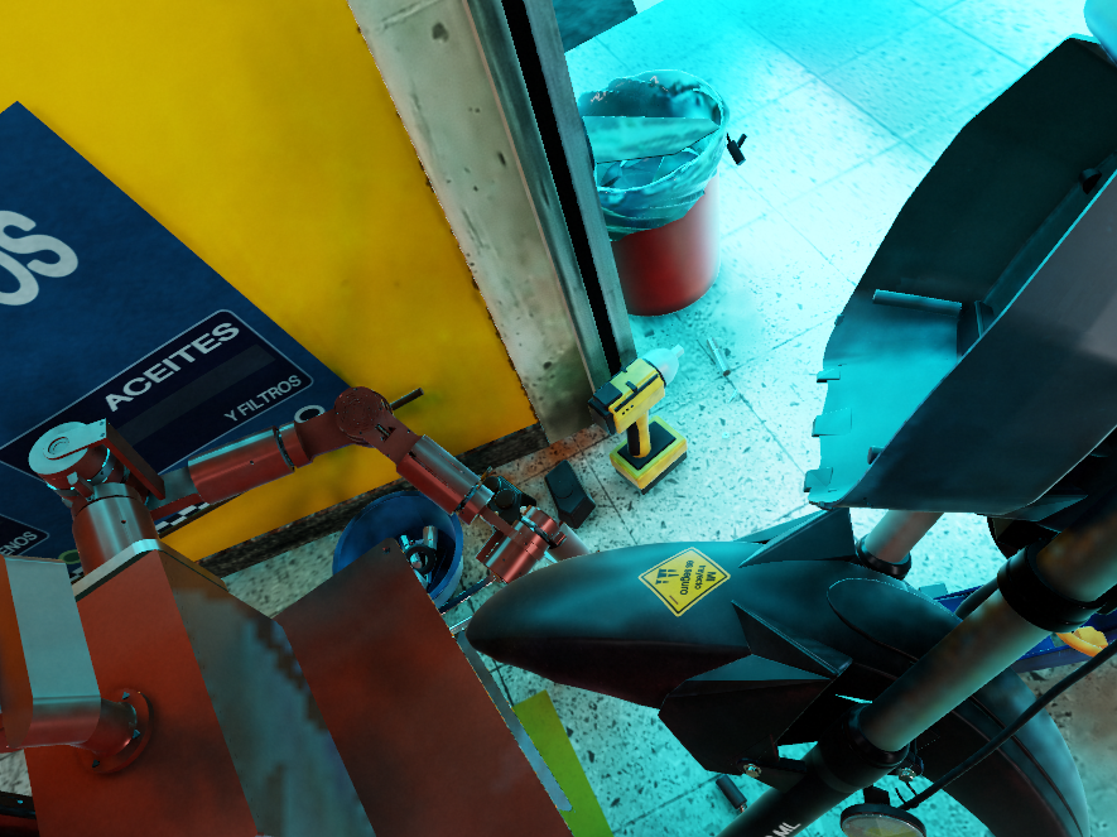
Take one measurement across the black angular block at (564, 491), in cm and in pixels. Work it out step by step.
True size ≈ 11.3 cm
Opposite edges: (551, 469), (583, 522)
Size in pixels = √((583 - 551)² + (522 - 469)²) = 62 px
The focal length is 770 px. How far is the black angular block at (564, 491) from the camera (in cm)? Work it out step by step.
Depth = focal length × true size / size in pixels = 770 × 11.3 / 62 = 140.3 cm
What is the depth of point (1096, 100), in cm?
37.9
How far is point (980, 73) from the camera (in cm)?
164.4
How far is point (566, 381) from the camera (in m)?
1.342
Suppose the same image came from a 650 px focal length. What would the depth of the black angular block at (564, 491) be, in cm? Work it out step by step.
Depth = focal length × true size / size in pixels = 650 × 11.3 / 62 = 118.5 cm
